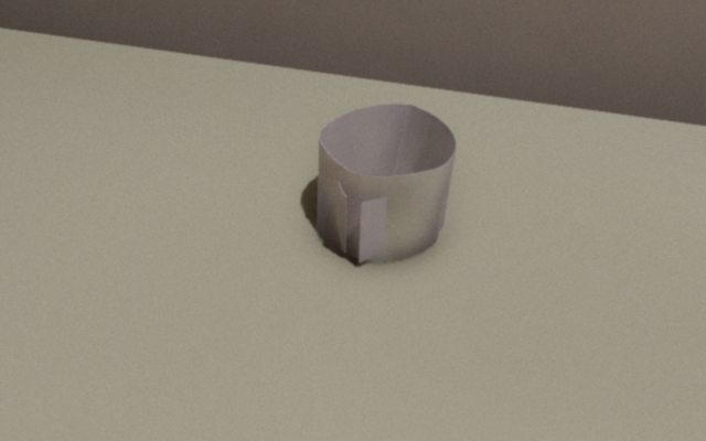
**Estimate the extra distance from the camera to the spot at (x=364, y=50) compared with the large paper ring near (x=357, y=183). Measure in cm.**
19.3

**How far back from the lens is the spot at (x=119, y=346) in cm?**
12.1

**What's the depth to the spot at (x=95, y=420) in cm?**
10.5

